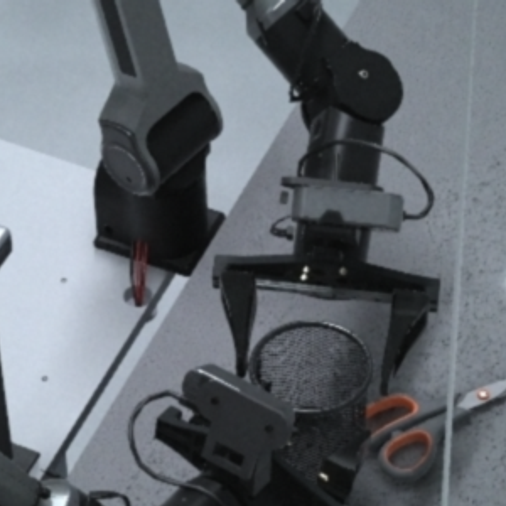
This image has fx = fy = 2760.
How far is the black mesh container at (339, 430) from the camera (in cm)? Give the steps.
Physical span ≈ 10.0 cm
Edges: (258, 340), (360, 433)
Apparent span = √((360 − 258)² + (433 − 340)²) = 138 px
Distance from the camera = focal length × physical span ÷ apparent span = 2760 × 10.0 ÷ 138 = 200.0 cm
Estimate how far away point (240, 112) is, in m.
3.610
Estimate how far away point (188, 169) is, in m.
2.344
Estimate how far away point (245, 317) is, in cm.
203.6
